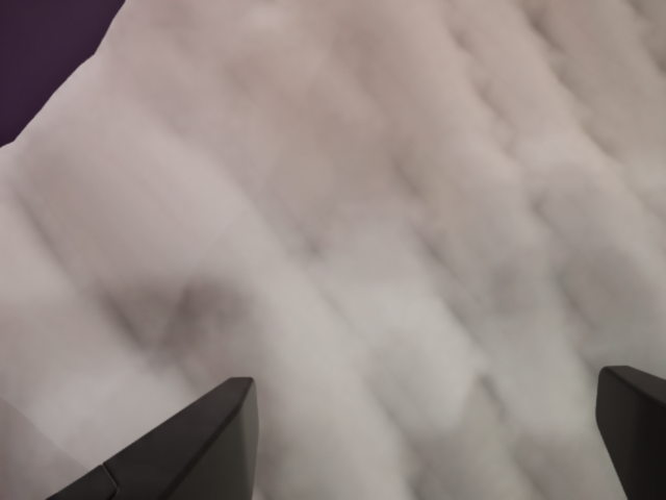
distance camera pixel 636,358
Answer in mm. Around 137 millimetres
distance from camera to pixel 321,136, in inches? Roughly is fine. Around 6 inches
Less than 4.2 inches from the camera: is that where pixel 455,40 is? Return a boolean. False
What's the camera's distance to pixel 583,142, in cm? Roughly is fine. Around 15 centimetres
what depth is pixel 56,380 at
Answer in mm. Around 145 millimetres
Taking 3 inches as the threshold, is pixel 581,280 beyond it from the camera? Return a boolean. True
